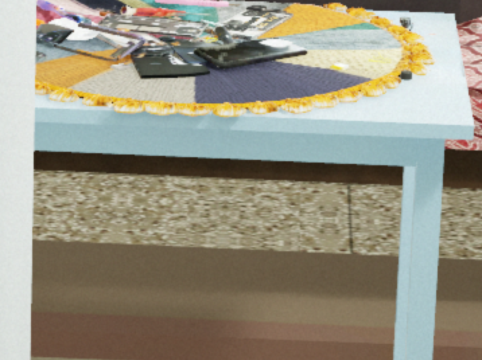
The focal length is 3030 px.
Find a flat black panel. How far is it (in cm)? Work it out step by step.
Location: (170, 63)
Edges: (134, 67), (205, 67)
Apparent size = 205 - 134 = 71 px
Physical size: about 9.8 cm
Depth = focal length * physical size / apparent size = 3030 * 9.8 / 71 = 418.2 cm
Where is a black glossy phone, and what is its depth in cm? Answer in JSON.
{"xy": [279, 51], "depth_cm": 420.2}
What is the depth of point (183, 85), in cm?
407.2
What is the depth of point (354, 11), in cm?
442.3
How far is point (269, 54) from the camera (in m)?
4.188
